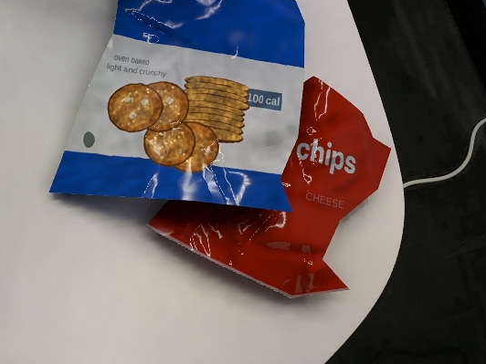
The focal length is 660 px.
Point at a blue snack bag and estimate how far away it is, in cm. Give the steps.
Location: (203, 67)
Opposite edges: (92, 78), (302, 97)
Apparent span = √((302 - 92)² + (97 - 78)²) = 211 px
Actual span ≈ 13.2 cm
Depth = focal length · actual span / apparent span = 660 · 13.2 / 211 = 41.3 cm
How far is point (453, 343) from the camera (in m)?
1.370
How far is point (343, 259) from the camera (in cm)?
43.8
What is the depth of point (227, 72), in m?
0.415
